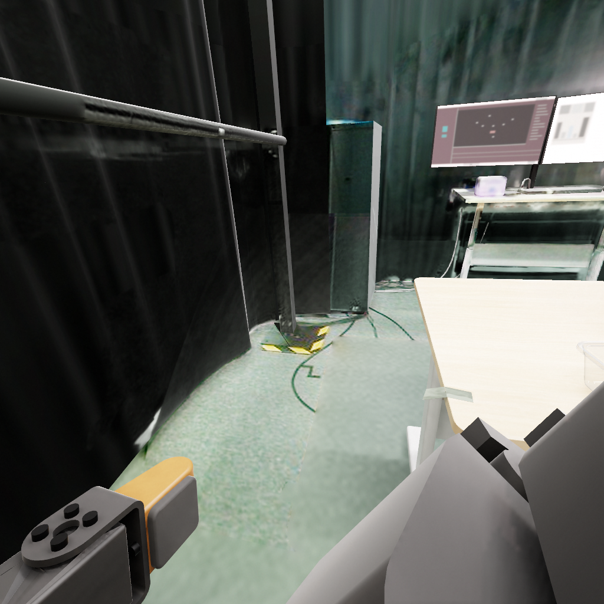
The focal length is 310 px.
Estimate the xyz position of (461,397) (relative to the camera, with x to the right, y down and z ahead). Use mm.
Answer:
(240, 144, 466)

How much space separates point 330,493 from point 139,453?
2.341 feet

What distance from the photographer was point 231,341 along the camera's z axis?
1576mm

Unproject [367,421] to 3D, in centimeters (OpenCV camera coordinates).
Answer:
(26.0, 47.1, 122.3)

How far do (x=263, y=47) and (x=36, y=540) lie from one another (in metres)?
1.675

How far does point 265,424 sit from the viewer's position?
1.240 metres

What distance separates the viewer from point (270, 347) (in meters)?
1.738

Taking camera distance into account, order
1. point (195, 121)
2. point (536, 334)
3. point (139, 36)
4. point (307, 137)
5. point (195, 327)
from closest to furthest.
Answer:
point (536, 334)
point (195, 121)
point (139, 36)
point (195, 327)
point (307, 137)

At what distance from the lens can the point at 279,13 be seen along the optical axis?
1373 mm

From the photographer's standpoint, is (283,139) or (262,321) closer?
(283,139)

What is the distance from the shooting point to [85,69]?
853 mm

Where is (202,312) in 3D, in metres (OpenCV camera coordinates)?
(-0.448, 0.049, 1.396)

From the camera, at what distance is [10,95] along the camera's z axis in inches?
14.36

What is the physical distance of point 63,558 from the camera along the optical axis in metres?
0.081

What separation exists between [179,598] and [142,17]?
5.419 ft

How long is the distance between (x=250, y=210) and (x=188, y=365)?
0.858 meters

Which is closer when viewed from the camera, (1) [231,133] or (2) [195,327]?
(1) [231,133]

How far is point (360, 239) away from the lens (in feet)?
5.844

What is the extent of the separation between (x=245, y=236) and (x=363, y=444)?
45.73 inches

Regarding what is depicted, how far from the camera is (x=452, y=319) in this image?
0.684 metres

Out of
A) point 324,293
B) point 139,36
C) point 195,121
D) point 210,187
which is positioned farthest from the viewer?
point 324,293

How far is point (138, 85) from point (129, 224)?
44.0cm

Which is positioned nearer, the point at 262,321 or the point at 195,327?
the point at 195,327
